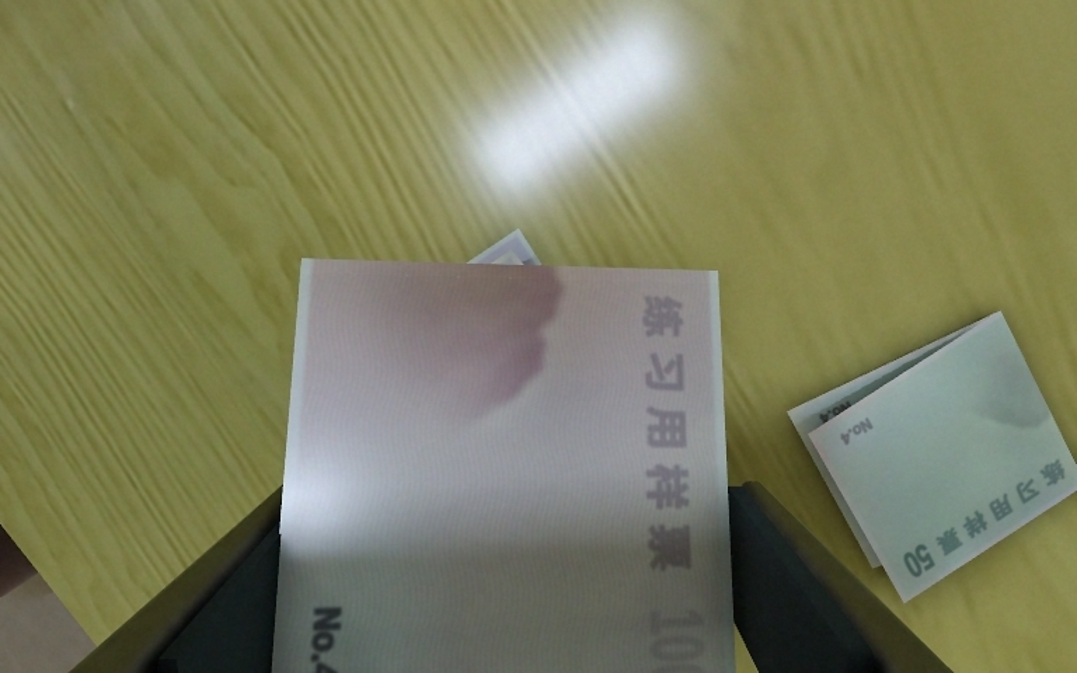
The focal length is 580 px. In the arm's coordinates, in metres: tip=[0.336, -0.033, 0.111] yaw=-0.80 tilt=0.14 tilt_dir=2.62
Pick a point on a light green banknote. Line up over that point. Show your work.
Light green banknote: pixel (945, 498)
Where the gripper would land: (567, 381)
Error right in the image ≈ 0.124 m
Error up in the image ≈ -0.034 m
Image right, in the arm's axes = (cos(yaw), sin(yaw)) = (cos(-0.80), sin(-0.80)) = (0.697, -0.717)
Image up, in the arm's axes = (-sin(yaw), cos(yaw)) = (0.717, 0.697)
Move = error right × image right + error up × image up = 0.124 × (0.697, -0.717) + (-0.034) × (0.717, 0.697) = (0.062, -0.113) m
Goal = tip + move = (0.336, -0.033) + (0.062, -0.113) = (0.398, -0.146) m
Distance to move = √(0.062² + (-0.113)²) = 0.129 m
Lined up before the move (within 0.02 m)? 0.129 ≥ 0.02, so no
